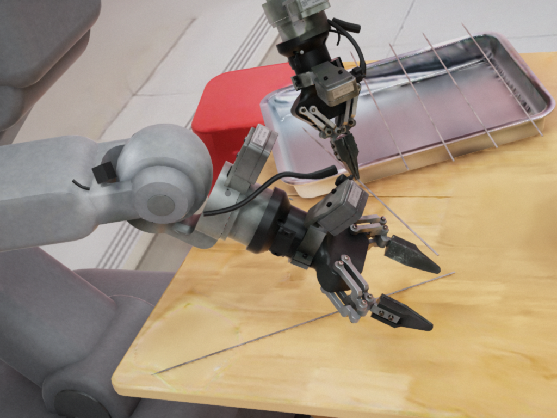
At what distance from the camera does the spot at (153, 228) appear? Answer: Around 106.3 cm.
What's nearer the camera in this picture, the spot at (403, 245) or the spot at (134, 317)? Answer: The spot at (403, 245).
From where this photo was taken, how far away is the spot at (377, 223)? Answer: Around 109.4 cm.
